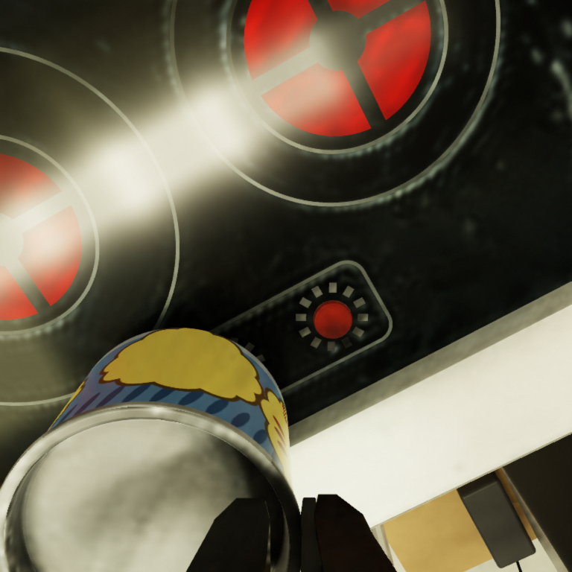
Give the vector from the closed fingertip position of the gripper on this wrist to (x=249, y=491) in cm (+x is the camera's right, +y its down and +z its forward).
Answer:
(-0.8, -0.8, 0.3)

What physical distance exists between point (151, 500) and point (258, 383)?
4.0cm

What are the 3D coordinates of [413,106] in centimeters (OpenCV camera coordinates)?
(3.6, -5.1, 17.8)

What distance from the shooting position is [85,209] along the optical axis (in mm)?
184

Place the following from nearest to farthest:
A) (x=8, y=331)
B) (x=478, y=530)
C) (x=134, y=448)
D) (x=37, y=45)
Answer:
(x=134, y=448) → (x=37, y=45) → (x=8, y=331) → (x=478, y=530)

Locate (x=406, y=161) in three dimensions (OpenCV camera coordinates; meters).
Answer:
(0.035, -0.036, 0.182)

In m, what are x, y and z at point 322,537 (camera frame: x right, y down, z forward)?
(0.007, 0.046, 0.114)

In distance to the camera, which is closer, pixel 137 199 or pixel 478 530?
pixel 137 199

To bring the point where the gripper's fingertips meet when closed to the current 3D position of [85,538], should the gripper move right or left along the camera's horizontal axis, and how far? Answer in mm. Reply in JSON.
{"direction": "left", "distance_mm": 44}

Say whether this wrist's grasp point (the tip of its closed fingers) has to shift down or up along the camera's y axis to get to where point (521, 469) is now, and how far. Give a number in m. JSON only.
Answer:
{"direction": "down", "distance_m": 0.186}

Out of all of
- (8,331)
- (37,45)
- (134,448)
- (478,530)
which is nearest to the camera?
(134,448)

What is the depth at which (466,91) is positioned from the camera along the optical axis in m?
0.177

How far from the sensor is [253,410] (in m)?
0.144

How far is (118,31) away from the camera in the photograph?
171 mm

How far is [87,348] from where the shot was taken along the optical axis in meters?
0.196

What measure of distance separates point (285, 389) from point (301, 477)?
3.6cm

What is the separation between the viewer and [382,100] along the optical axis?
17.7cm

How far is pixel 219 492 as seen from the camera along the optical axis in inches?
5.33

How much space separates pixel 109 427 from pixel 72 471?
0.013 meters

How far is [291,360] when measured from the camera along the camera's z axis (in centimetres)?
19.8

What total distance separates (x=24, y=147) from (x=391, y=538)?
882mm

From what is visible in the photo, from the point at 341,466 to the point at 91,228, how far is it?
11.4 cm

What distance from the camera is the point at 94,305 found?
0.630ft

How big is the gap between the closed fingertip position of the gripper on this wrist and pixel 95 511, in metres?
0.041

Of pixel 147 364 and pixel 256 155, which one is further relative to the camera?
pixel 256 155

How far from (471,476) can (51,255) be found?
156 mm
